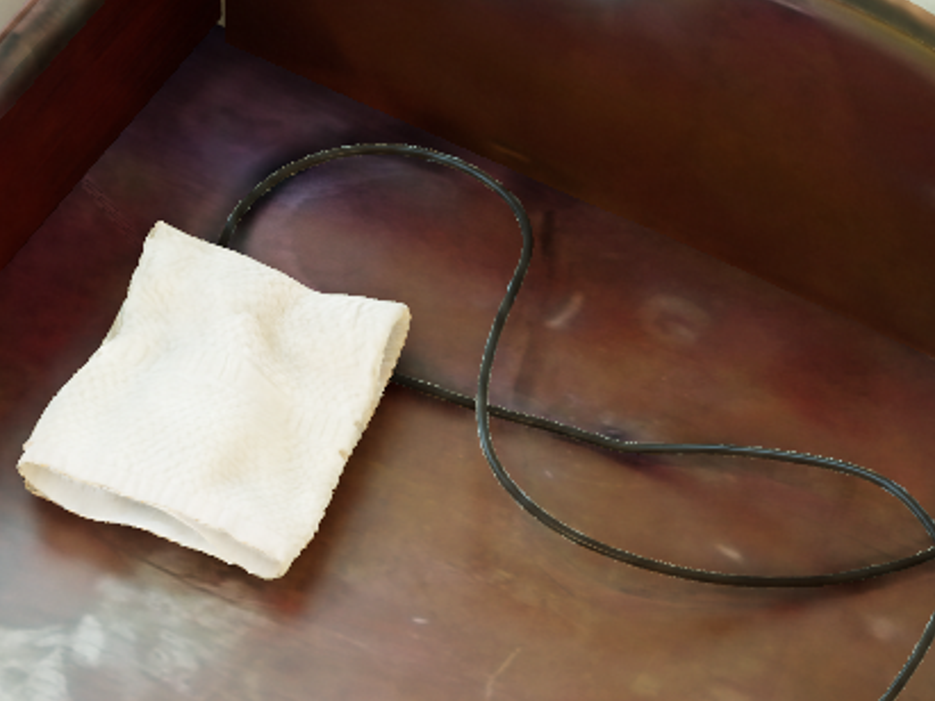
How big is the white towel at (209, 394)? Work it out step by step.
Actual span ≈ 11.0 cm
Edges: (102, 345), (347, 458)
Apparent span = √((347 − 102)² + (458 − 345)²) = 270 px
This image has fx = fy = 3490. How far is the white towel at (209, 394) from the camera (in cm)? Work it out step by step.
Distance = focal length × actual span ÷ apparent span = 3490 × 11.0 ÷ 270 = 142.2 cm
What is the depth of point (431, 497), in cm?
140.1
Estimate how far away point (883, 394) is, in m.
1.419
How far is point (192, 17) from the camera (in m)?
1.527
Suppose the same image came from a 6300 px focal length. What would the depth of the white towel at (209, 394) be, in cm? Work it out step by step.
Distance = focal length × actual span ÷ apparent span = 6300 × 11.0 ÷ 270 = 256.7 cm
